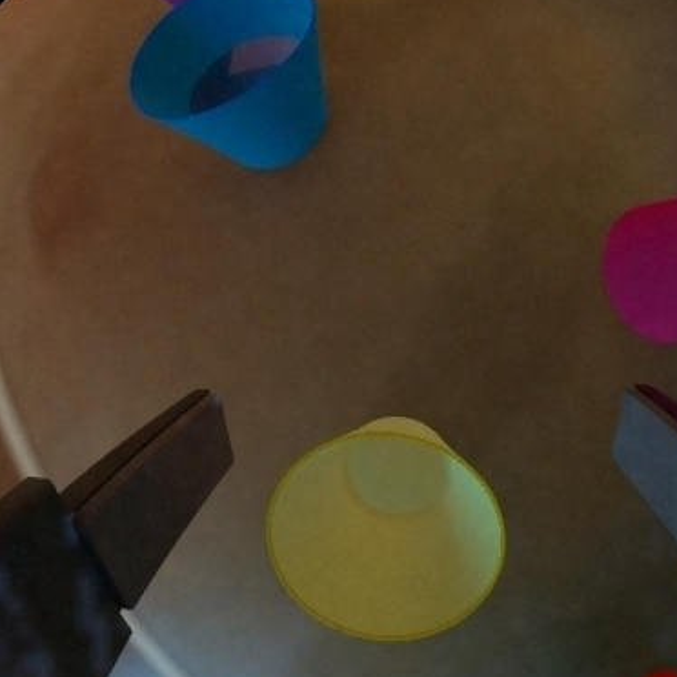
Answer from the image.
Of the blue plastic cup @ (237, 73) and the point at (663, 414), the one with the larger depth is the blue plastic cup @ (237, 73).
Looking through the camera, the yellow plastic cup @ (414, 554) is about 0.17 m away.
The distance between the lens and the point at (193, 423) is 0.08 m.
